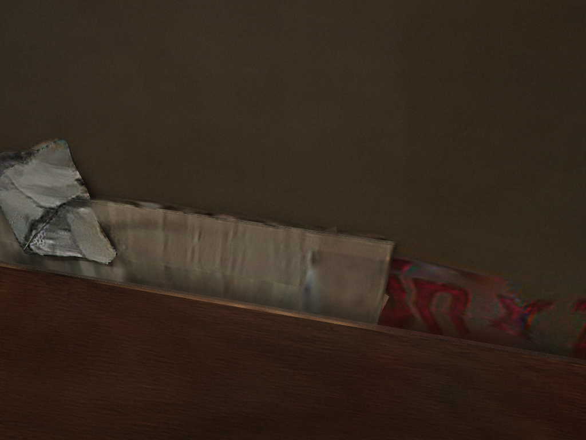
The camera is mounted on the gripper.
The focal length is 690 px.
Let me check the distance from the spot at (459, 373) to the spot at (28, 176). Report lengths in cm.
19.4 cm

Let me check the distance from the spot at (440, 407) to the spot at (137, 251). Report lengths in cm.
14.4 cm

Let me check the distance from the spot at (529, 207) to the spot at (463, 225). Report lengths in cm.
2.5 cm

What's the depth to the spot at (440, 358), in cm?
27.6 cm

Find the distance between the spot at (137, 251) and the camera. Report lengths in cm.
30.3 cm

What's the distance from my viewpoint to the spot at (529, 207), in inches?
10.0 in

